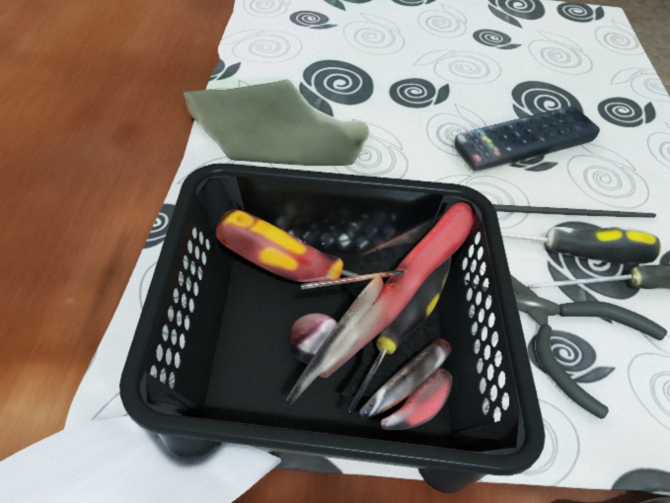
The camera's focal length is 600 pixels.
> Report the depth value at the red yellow screwdriver @ [261, 251]. (in millimeters)
367
> Does the black remote control @ [528, 129] sit beyond the 300 millimeters mark from the camera?
Yes.
> Which object has the greater depth, the dark grey pliers @ [588, 402] or the olive green cloth @ [277, 126]?
olive green cloth
> Tell me if the yellow black screwdriver @ [622, 251] is farther away than pixel [646, 178].
No.
> Does the camera see pixel [229, 14] from a shorter distance than pixel [186, 130]?
No.
